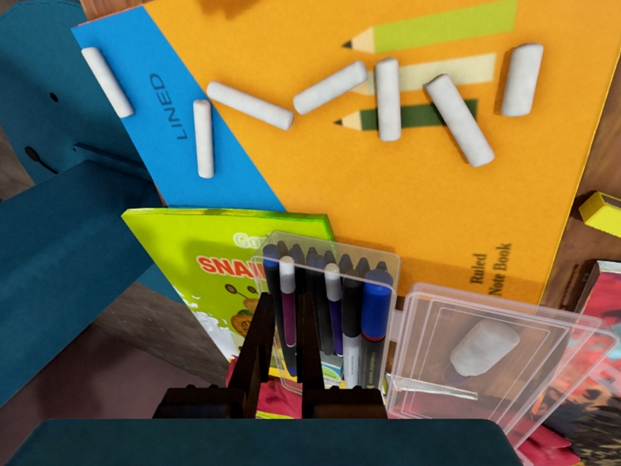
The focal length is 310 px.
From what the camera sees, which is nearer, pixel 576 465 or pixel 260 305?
pixel 260 305

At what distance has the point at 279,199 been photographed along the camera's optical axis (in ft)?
0.617

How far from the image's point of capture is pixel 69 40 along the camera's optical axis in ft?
1.224

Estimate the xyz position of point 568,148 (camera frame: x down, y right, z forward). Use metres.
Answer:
(-0.032, 0.097, 0.119)

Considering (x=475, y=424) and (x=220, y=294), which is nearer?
(x=475, y=424)

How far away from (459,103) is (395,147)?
32 mm

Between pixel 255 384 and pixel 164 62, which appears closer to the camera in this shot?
pixel 255 384

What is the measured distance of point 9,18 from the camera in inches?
15.23

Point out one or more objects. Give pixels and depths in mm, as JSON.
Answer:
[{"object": "white stick", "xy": [271, 117], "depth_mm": 147}, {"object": "clear plastic pencil case", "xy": [456, 328], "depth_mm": 165}, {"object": "purple felt pen", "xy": [289, 299], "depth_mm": 192}]

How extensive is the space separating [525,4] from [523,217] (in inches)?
3.22

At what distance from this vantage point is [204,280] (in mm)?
266

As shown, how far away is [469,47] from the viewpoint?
0.111 metres

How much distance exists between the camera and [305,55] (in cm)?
13.3

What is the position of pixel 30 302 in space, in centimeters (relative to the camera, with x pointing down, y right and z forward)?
(7.6, -30.6, 33.8)

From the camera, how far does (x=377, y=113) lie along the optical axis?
0.137 meters

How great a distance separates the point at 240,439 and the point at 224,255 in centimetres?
15.6

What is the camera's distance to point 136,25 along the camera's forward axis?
15.4 cm

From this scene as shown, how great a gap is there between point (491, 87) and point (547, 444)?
0.809 feet
